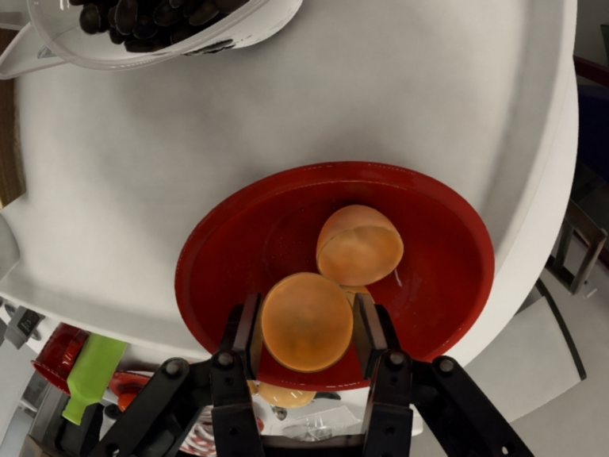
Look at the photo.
Tell which is farther away: the green bottle at (103, 362) or the eggshell at (357, 252). Use a full sentence. Comparing how far the green bottle at (103, 362) and the eggshell at (357, 252) are from the camera, the farther is the green bottle.
At what distance from the camera does the spot at (15, 113) appear? Use a full sentence. Relative to the camera, the spot at (15, 113) sits at a depth of 11 cm.
checking depth order, the spot at (554, 163) or the spot at (72, 271) nearer the camera? Use a full sentence. Of the spot at (554, 163) and the spot at (72, 271), nearest the camera position is the spot at (554, 163).
Any idea how far the eggshell at (357, 252) is from the green bottle at (103, 362)? Use a full sentence. In the real scene, the eggshell at (357, 252) and the green bottle at (103, 362) are separated by 28 cm, point to point.
quick q: the spot at (304, 178) farther from cam than the spot at (518, 267)? Answer yes or no. no
How far is the spot at (518, 267) located from the spot at (15, 113)? Use a full sentence. Between the spot at (518, 267) and the spot at (15, 113), the distance is 43 cm.
I need to know which is nearer the camera, the spot at (141, 232) or the spot at (230, 228). Use a full sentence. Between the spot at (141, 232) and the spot at (230, 228), the one that comes first in depth is the spot at (230, 228).
